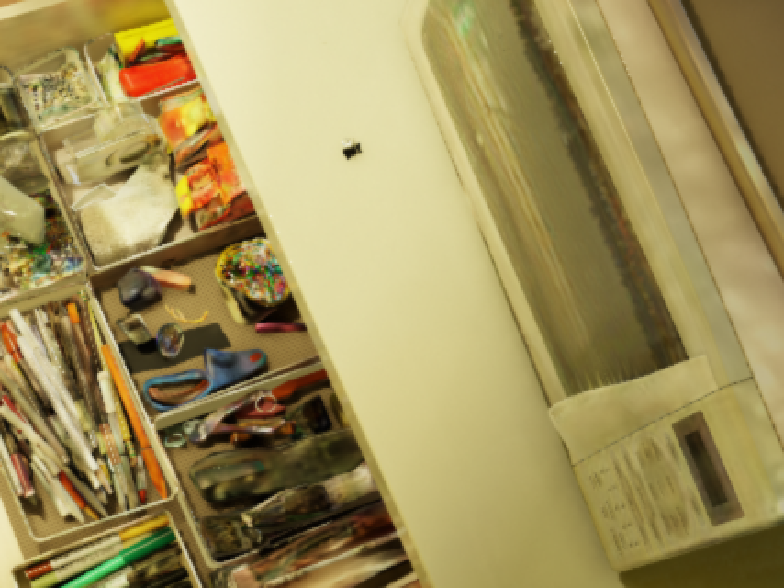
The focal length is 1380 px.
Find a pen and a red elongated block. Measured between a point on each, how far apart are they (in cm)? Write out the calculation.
Pen: at (105, 429), depth ≈ 128.2 cm
Red elongated block: at (136, 83), depth ≈ 137.0 cm
Difference across the image ≈ 34.1 cm
Depth difference = 137.0 - 128.2 = 8.8 cm
Total distance = √(difference across the image² + depth difference²) = √(34.1² + 8.8²) = 35.2 cm
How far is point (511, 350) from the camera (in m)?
1.194
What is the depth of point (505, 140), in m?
1.073
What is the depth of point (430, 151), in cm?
122.9
